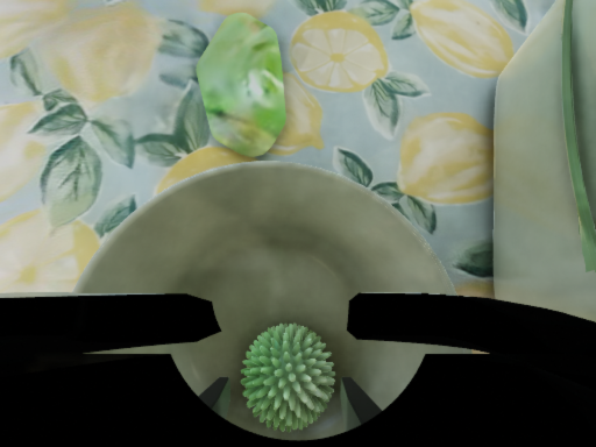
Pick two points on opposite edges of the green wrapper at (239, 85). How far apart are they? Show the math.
Real size: about 5.7 cm
Opposite edges: (201, 91), (282, 79)
Size in the image = sqrt((282 - 201)^2 + (91 - 79)^2) = 82 px
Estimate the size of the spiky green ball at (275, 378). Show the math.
Real size: about 4.3 cm
Opposite edges: (241, 381), (335, 373)
Size in the image = sqrt((335 - 241)^2 + (381 - 373)^2) = 94 px
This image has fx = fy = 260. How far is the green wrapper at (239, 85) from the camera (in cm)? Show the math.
Distance from the camera = focal length * real size / size in the image = 260 * 5.7 / 82 = 18.1 cm
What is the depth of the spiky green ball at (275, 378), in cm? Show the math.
Distance from the camera = focal length * real size / size in the image = 260 * 4.3 / 94 = 11.9 cm
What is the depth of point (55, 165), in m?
0.171
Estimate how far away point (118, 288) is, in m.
0.108
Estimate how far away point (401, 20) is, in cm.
21.1
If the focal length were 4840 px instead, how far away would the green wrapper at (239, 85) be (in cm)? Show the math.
Distance from the camera = focal length * real size / size in the image = 4840 * 5.7 / 82 = 336.4 cm
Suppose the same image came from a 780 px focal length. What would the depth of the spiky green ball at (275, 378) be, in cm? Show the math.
Distance from the camera = focal length * real size / size in the image = 780 * 4.3 / 94 = 35.7 cm
